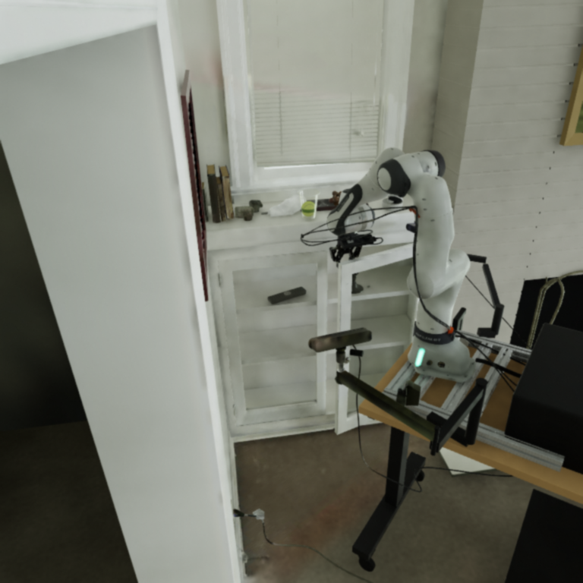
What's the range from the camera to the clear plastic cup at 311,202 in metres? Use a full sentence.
From the viewpoint of this photo, the clear plastic cup at 311,202 is 2.1 m away.
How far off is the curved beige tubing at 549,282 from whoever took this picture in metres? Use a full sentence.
The curved beige tubing at 549,282 sits 2.4 m from the camera.
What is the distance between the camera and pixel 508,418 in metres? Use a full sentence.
Relative to the camera, pixel 508,418 sits at a depth of 1.4 m.
